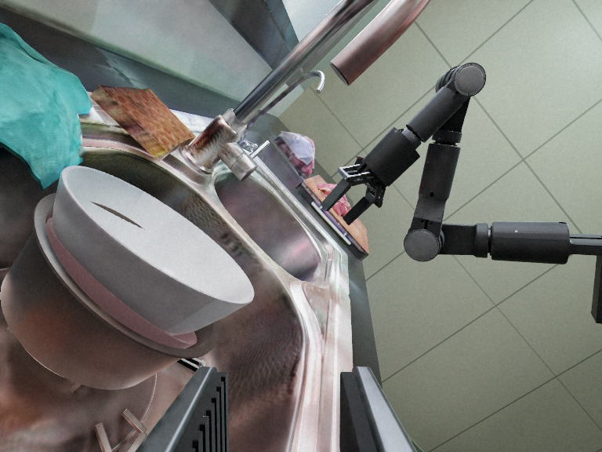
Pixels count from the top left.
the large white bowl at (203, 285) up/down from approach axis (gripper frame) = 0.046 metres down
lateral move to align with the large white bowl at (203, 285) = 0.108 metres to the left
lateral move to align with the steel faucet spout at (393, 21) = 0.071 metres to the right
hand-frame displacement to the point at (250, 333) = 0.066 metres to the left, 0.134 metres down, 0.376 metres forward
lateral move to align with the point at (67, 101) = 0.206 metres to the left
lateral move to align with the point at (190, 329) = 0.089 metres to the left
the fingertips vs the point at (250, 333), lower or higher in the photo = lower
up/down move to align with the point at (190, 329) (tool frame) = 0.058 metres down
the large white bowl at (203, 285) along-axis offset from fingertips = 0.302 metres
